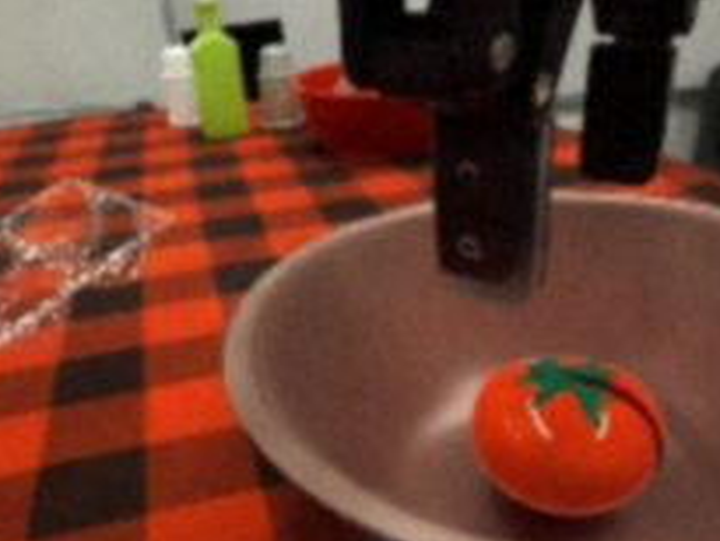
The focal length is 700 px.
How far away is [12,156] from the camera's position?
68.0 centimetres

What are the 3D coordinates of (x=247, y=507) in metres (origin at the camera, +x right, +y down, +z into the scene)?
(-0.040, 0.085, 0.238)

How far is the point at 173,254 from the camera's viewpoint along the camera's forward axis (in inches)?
17.54

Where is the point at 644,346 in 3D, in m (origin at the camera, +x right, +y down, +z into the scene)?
(0.111, 0.031, 0.271)

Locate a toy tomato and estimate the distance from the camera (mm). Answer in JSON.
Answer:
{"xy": [581, 370], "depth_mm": 220}

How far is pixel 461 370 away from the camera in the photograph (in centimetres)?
28.2

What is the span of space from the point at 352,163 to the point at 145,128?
27.0 centimetres

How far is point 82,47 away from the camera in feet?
4.96

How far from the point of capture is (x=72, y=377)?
32.2 cm

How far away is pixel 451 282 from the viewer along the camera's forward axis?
0.15 meters

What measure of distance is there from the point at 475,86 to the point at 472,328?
191mm

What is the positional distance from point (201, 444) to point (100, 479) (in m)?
0.04

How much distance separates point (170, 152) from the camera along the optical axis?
2.161ft

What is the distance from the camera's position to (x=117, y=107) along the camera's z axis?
1.53 m
